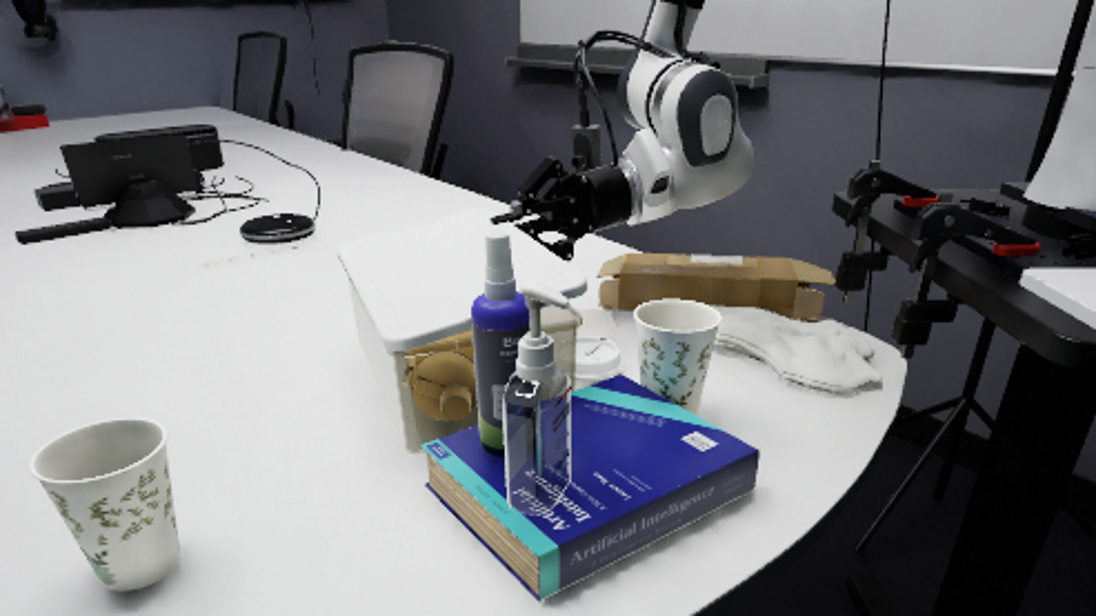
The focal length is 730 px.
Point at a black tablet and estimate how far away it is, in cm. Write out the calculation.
Position in the image: (110, 179)
Endpoints: (76, 189), (195, 177)
Size in pixels = sqrt((195 - 76)^2 + (189 - 177)^2) = 120 px
Physical size ≈ 23.5 cm
Depth = focal length * physical size / size in pixels = 730 * 23.5 / 120 = 143.0 cm
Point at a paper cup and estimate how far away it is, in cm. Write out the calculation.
Position in the image: (136, 499)
Endpoints: (94, 422), (114, 588)
Size in pixels = sqrt((114 - 94)^2 + (588 - 422)^2) = 167 px
Physical size ≈ 12.7 cm
Depth = focal length * physical size / size in pixels = 730 * 12.7 / 167 = 55.5 cm
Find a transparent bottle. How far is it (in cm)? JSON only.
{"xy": [534, 432], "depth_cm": 52.0}
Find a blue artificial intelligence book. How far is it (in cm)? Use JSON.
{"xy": [619, 468], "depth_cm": 61.4}
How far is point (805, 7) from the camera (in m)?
1.916
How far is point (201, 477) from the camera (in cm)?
68.6
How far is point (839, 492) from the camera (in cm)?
65.5
